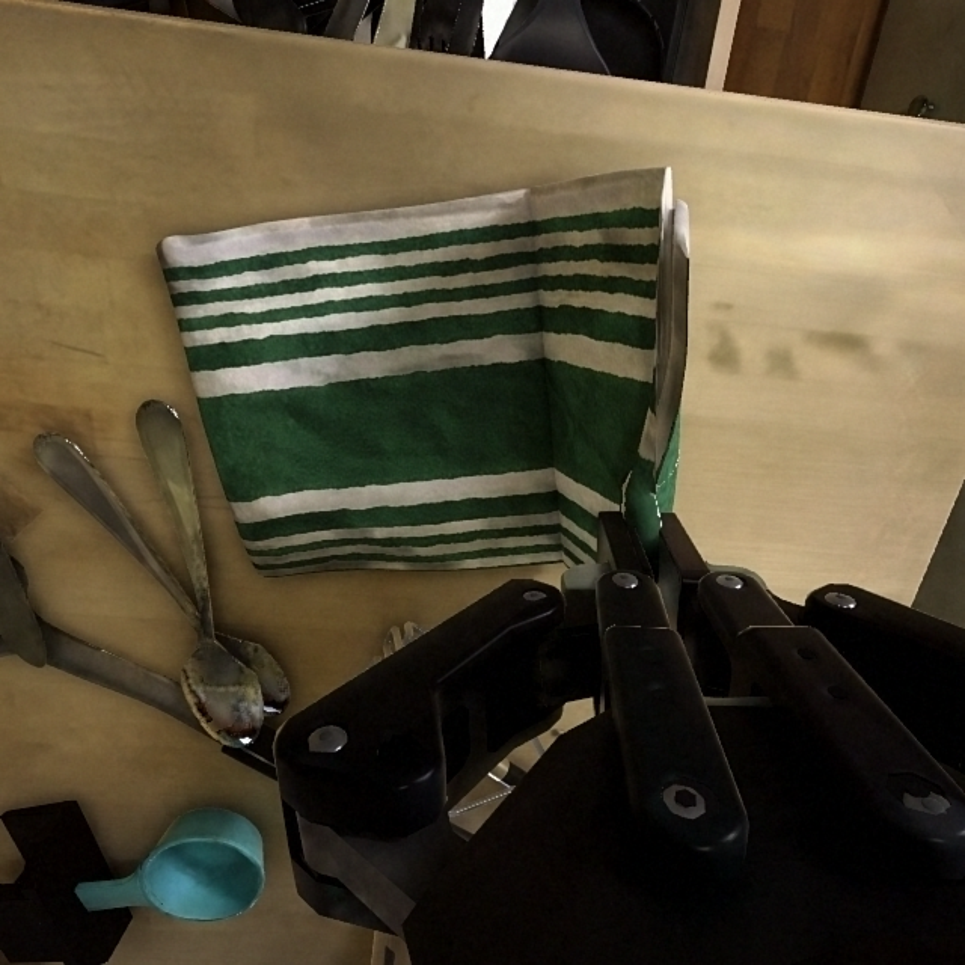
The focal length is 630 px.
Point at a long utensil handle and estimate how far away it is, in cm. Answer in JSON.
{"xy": [97, 665], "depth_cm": 34.8}
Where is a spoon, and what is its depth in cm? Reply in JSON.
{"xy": [53, 456], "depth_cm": 29.8}
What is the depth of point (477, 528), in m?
0.325
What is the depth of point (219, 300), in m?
0.277
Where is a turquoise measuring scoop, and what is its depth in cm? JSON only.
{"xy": [225, 879], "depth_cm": 40.7}
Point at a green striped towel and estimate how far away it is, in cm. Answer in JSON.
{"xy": [386, 419], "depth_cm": 30.1}
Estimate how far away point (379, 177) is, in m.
0.267
